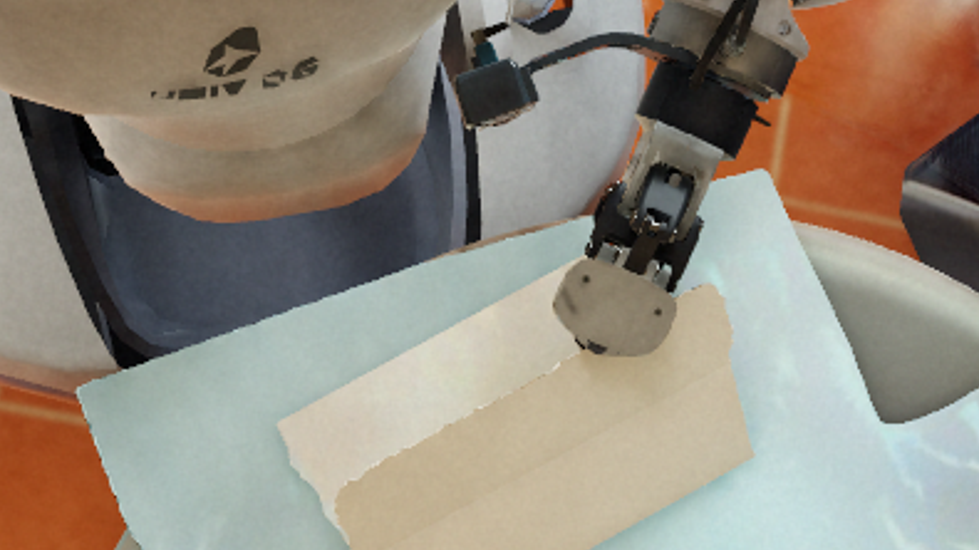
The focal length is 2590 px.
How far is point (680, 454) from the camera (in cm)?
142.3
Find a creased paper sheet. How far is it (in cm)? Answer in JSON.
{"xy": [601, 437], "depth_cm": 139.0}
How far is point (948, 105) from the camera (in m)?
2.214
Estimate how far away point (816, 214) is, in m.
2.188
